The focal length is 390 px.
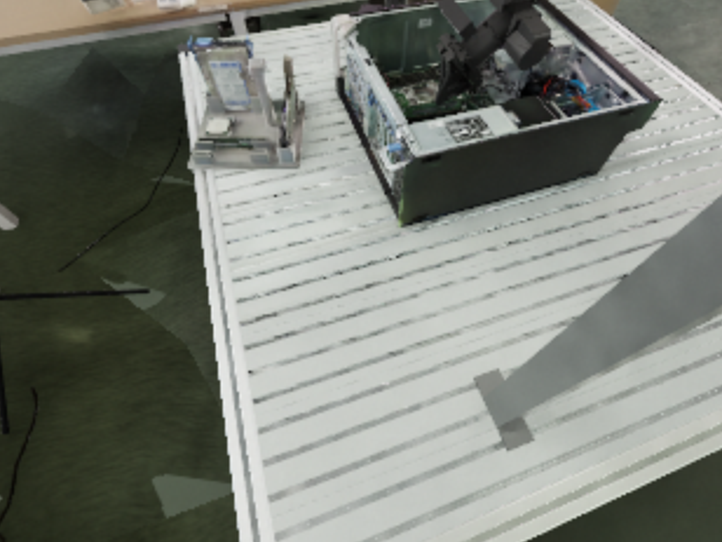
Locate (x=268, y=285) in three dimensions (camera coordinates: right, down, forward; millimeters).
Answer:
(-149, 21, 650)

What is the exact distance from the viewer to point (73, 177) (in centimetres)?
188.3

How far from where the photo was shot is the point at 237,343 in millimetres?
603

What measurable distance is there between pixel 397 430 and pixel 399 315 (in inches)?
6.52

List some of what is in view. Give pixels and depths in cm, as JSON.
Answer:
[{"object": "grey parts holder", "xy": [249, 120], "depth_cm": 83.8}, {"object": "hard drive", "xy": [233, 66], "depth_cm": 75.8}]

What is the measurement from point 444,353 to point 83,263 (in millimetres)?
1651

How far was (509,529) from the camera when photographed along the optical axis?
495 mm

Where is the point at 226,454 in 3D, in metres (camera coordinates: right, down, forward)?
(-0.420, 0.574, 1.297)

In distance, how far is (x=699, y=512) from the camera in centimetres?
118.9

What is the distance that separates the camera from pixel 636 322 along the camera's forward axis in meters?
0.245

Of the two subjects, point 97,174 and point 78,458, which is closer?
point 78,458

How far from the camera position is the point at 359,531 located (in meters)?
0.488

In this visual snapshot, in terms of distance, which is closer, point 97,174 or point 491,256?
point 491,256

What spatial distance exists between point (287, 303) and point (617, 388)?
507 mm

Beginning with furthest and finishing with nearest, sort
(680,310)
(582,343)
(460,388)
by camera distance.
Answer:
(460,388), (582,343), (680,310)

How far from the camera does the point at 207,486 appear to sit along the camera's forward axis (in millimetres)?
1255

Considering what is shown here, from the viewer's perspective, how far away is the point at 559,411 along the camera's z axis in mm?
546

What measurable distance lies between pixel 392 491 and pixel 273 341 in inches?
10.46
